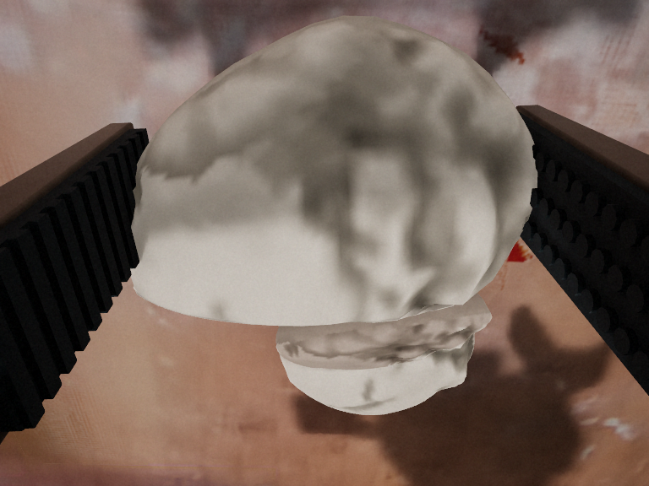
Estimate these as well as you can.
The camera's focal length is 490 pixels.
| depth reading for pixel 188,442 | 0.249 m |
| camera range to pixel 471,63 | 0.074 m |
| which farther pixel 314,376 vs pixel 499,428 | Pixel 499,428 |
